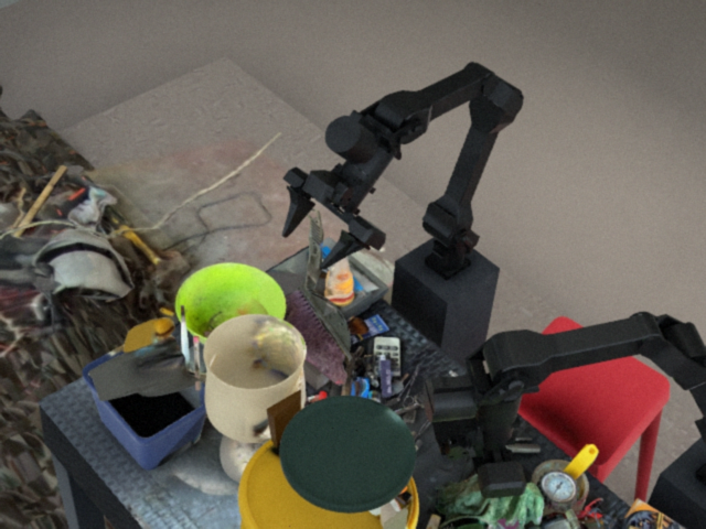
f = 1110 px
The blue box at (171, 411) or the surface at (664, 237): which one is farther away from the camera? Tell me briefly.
I think the surface at (664, 237).

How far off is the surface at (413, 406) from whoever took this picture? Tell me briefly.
Its depth is about 1.83 m.

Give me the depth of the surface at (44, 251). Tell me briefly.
Close to 2.73 m.

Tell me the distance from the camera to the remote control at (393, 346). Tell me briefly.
Maybe 1.91 m.

